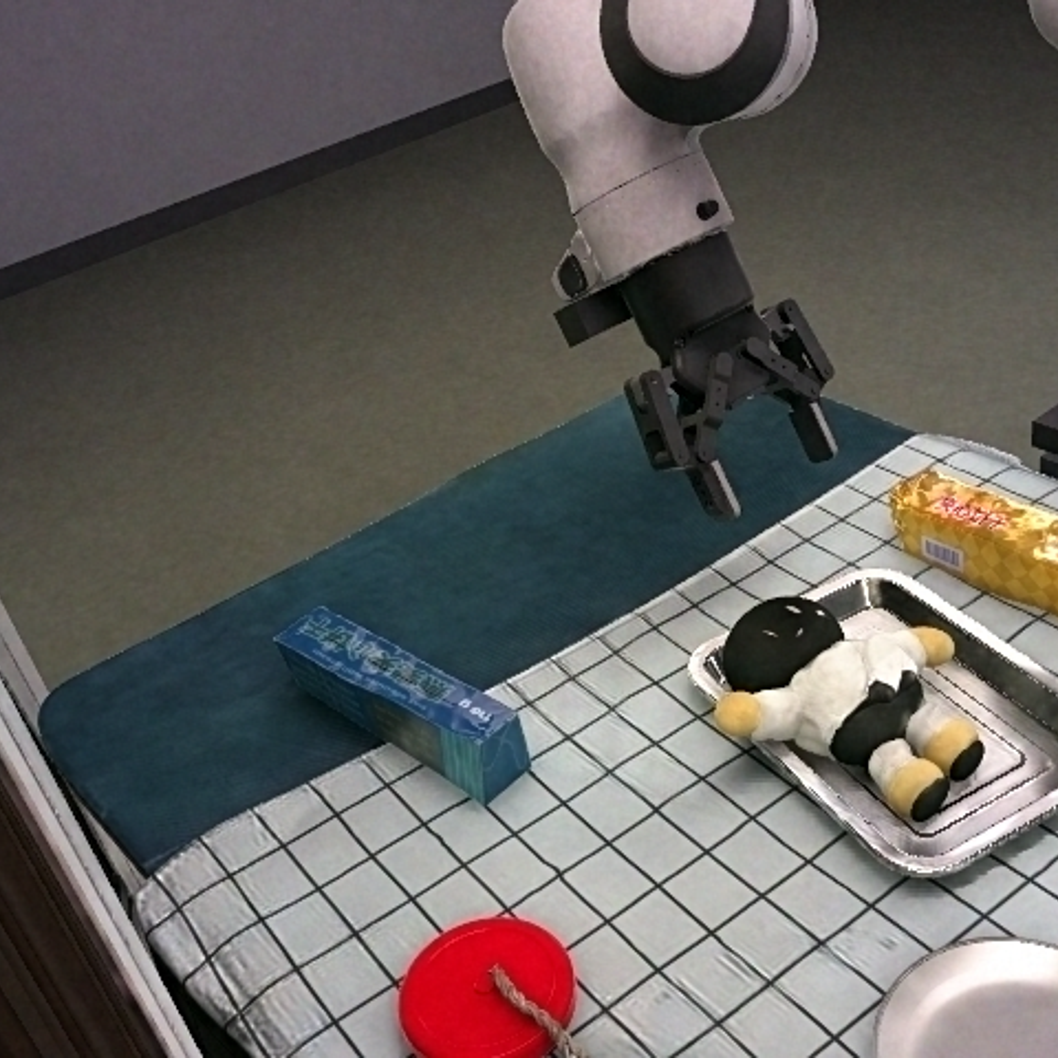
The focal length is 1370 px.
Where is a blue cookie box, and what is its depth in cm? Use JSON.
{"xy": [492, 752], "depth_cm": 83.1}
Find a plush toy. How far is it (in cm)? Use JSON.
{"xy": [878, 688], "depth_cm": 79.3}
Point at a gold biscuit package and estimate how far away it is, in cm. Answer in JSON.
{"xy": [995, 563], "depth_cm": 92.9}
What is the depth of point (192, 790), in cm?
90.1
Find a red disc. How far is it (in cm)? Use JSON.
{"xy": [483, 1015], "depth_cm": 69.8}
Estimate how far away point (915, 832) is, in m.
0.78
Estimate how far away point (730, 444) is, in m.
1.17
